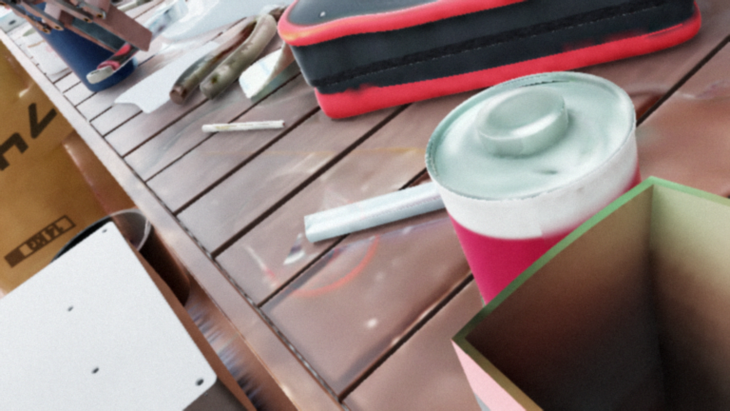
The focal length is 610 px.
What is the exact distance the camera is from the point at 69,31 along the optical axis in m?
0.642

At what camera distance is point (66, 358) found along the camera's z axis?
908 millimetres

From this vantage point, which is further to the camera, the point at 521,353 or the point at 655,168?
the point at 655,168

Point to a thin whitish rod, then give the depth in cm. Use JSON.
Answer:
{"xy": [246, 126], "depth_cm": 47.3}

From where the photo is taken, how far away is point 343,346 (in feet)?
0.907

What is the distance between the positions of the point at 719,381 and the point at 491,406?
2.69 inches

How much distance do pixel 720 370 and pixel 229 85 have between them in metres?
0.484

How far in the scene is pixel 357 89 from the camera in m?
0.416

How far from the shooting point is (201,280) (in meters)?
0.355

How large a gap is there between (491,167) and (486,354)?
0.322ft

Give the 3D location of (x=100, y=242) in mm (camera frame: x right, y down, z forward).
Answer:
(-488, 67, 1133)

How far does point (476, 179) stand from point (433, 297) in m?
0.090

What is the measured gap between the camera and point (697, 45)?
0.342 m

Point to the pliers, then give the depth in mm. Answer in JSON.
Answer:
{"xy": [220, 58], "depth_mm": 594}

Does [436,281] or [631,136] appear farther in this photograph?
[436,281]

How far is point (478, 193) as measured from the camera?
0.199 meters

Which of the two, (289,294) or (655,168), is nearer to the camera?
(655,168)

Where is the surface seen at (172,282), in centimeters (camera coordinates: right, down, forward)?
(-47.8, 19.0, 152.8)

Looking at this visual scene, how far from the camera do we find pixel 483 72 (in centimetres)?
38.4
